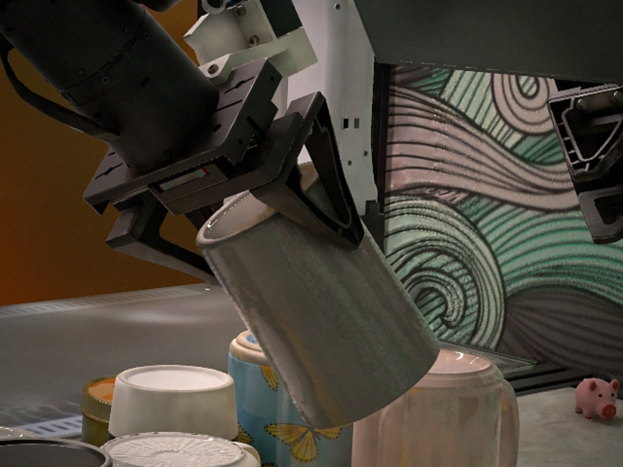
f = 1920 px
### Nearer to camera: the grey mug at (x=297, y=302), or the small pig at (x=600, y=400)?
The grey mug.

### Measured from the camera, is point (x=63, y=417) farther than point (x=582, y=331)?
no

### Range to point (x=496, y=448)? A rough figure will do.
Depth: 1.1 m.

### Find the distance between point (x=582, y=331) and the small pig at (x=600, y=400). A rough figure will do.
Roughly 0.2 m in a straight line.

### quick q: point (x=179, y=130) farther from cam than point (x=470, y=285)?
no

